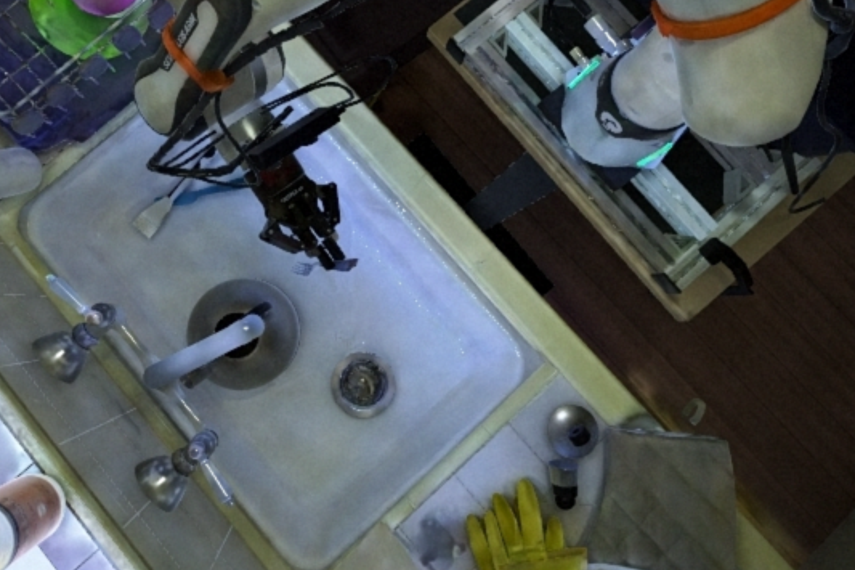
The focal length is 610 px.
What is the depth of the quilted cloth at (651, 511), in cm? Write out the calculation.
Physical size ≈ 18.1 cm
Edge pixels: (601, 507), (736, 520)
Size in pixels = √((736 − 601)² + (520 − 507)²) = 136 px
Depth = focal length × physical size / size in pixels = 610 × 18.1 / 136 = 81.2 cm
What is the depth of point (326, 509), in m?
1.031
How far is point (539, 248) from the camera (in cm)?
186.4
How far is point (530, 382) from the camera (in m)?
0.920
